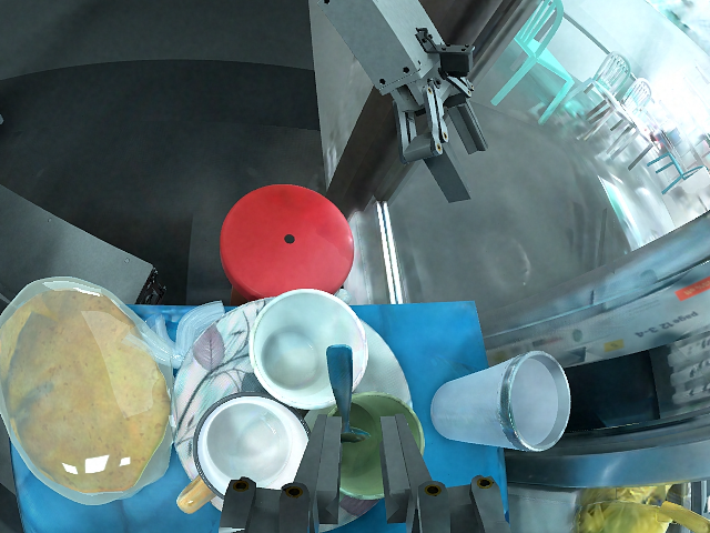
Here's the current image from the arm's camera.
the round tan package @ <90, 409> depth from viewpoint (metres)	0.197
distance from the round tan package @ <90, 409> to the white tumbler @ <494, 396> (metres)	0.341
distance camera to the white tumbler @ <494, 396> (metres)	0.236
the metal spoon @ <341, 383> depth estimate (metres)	0.175
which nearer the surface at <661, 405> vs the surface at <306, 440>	surface at <306, 440>
